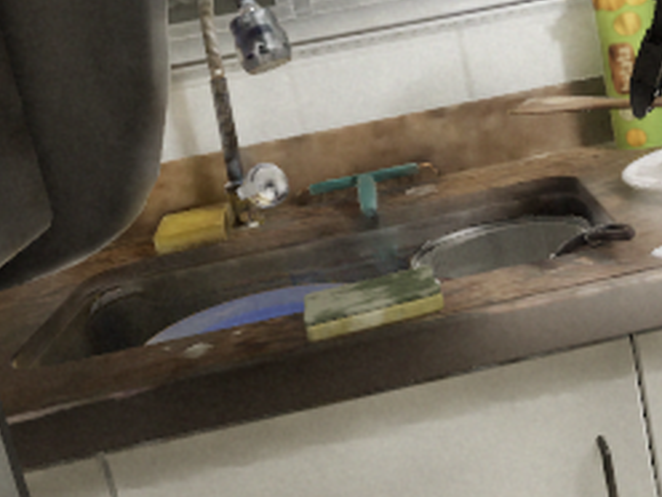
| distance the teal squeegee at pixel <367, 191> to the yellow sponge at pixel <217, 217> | 0.6 ft. |
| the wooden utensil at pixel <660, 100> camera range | 3.4 ft. |
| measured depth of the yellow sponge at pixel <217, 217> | 4.1 ft. |
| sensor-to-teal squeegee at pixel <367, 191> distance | 4.1 ft. |
